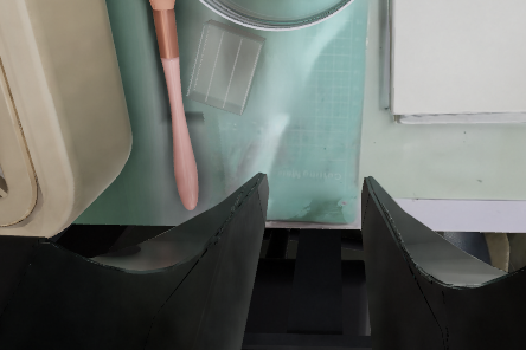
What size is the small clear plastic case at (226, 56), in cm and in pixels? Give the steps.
Real size ~ 5.3 cm
Opposite edges: (212, 106), (235, 28)
Size in pixels = sqrt((235 - 212)**2 + (106 - 28)**2) = 81 px
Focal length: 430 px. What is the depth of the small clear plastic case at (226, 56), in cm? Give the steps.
Depth = focal length * real size / size in pixels = 430 * 5.3 / 81 = 28.1 cm
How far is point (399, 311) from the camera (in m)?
0.09
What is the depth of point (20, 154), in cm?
22.0
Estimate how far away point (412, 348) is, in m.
0.07
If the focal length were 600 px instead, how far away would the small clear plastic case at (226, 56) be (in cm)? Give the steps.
Depth = focal length * real size / size in pixels = 600 * 5.3 / 81 = 39.3 cm
